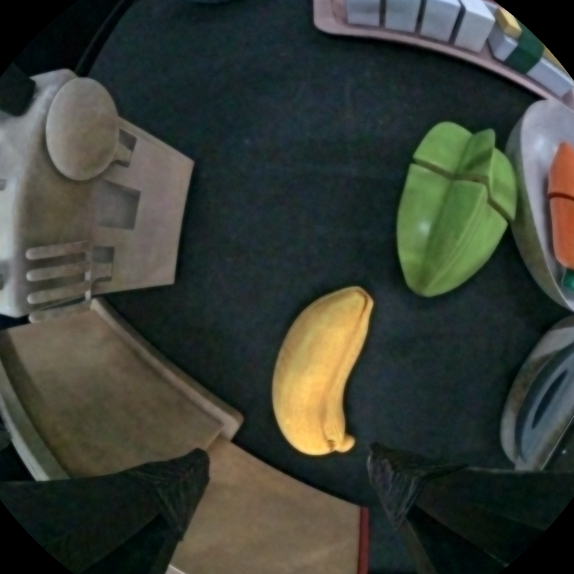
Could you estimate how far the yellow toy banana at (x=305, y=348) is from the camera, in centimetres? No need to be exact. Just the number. 9
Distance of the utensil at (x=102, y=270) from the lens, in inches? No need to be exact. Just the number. 3
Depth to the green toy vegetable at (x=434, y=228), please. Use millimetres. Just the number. 77
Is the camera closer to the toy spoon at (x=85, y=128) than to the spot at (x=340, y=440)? Yes
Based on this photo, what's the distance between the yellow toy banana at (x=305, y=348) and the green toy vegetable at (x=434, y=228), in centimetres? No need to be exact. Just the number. 7
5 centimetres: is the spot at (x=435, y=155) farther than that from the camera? Yes
